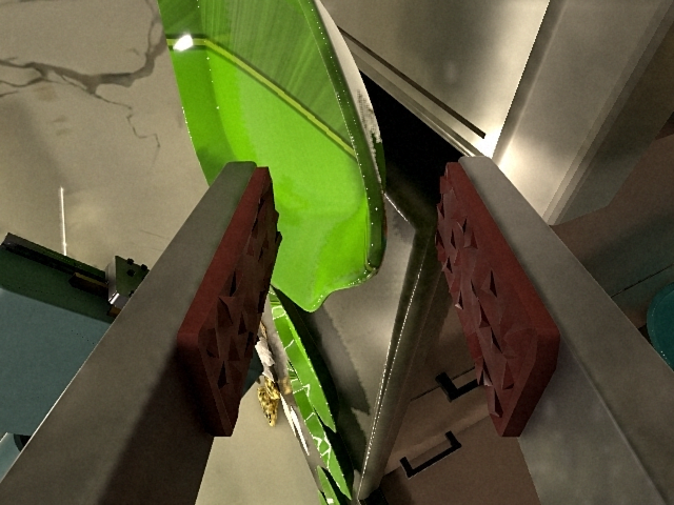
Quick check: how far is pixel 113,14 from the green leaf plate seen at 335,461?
28.7 inches
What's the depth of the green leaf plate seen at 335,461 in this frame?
24.9 inches
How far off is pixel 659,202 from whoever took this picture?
15.5 inches
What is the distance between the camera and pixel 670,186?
14.9 inches
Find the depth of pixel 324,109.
4.6 inches
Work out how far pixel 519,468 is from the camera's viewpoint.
27.1 inches
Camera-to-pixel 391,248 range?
9.9 inches
